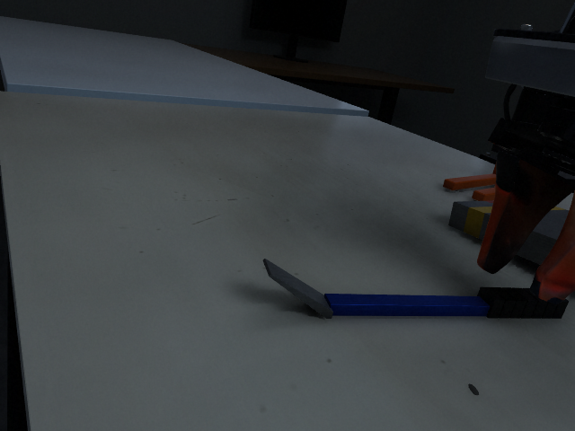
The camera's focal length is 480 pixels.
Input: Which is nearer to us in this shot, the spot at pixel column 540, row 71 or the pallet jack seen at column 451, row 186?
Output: That's the spot at pixel column 540, row 71.
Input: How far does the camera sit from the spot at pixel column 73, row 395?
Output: Somewhere near 195 millimetres.
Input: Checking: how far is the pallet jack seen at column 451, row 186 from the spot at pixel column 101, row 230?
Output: Just about 407 millimetres.
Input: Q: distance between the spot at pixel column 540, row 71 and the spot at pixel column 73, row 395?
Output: 258 millimetres
